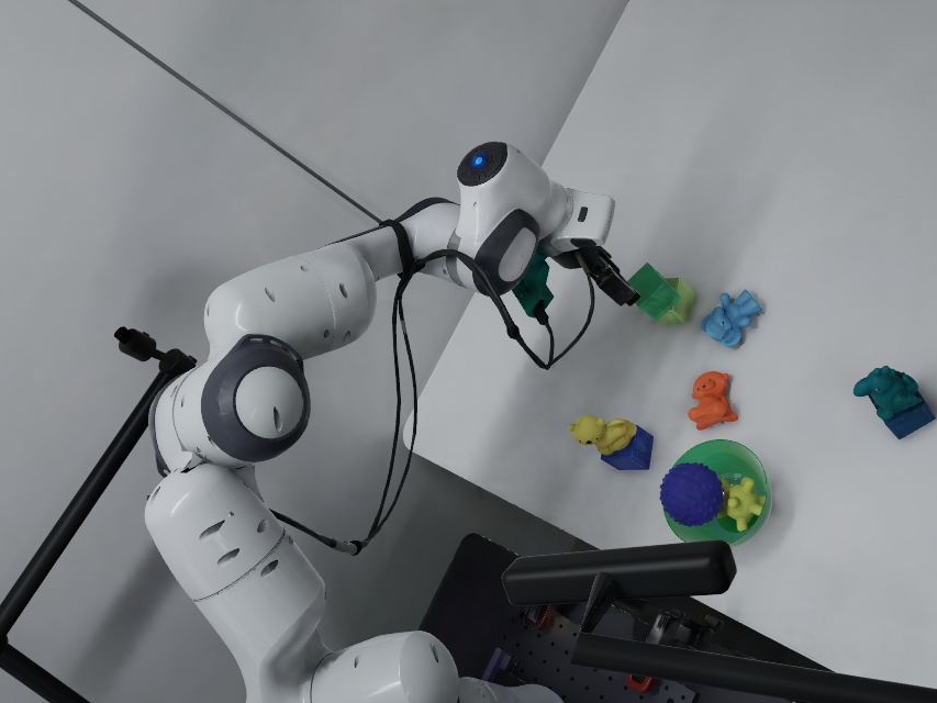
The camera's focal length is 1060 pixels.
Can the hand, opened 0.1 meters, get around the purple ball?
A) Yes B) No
A
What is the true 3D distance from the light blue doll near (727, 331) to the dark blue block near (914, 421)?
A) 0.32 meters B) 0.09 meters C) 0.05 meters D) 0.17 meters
A
